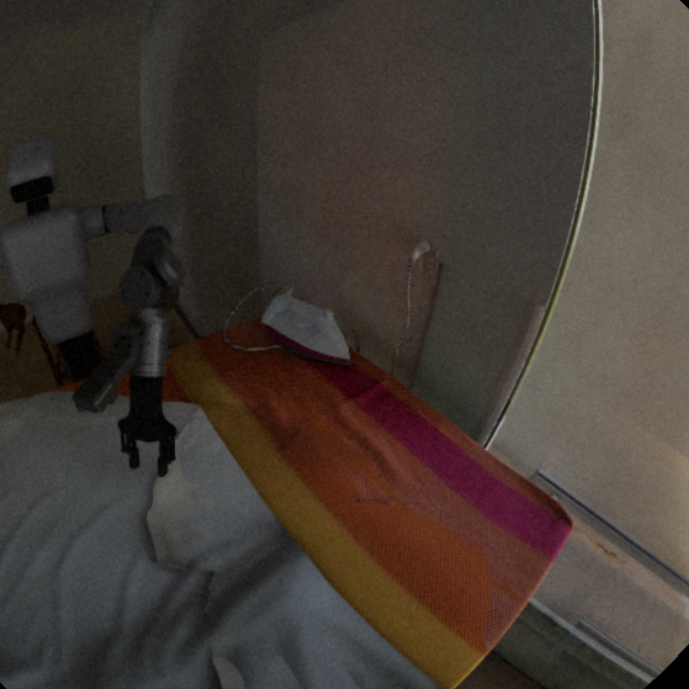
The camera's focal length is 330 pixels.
Between the spot at <190, 255> and the spot at <403, 413>, the nearer to the camera turns out to be the spot at <403, 413>.
The spot at <254, 54> has a depth from the camera of 72.0cm.
From the camera's viewpoint, the farther of the spot at <155, 445> and the spot at <17, 297> is the spot at <17, 297>.
Measured point to point, the spot at <254, 54> and the spot at <155, 445> are 109.6cm apart.
The distance from the spot at <57, 422> to the spot at <17, 297> is 41.0cm.
The spot at <206, 666> appears at a camera distance of 22.5cm.
Along the camera's viewing axis, the spot at <57, 422> is 47.5cm out.
The distance from the spot at <403, 413> to the spot at <206, 666> is 52.6cm.
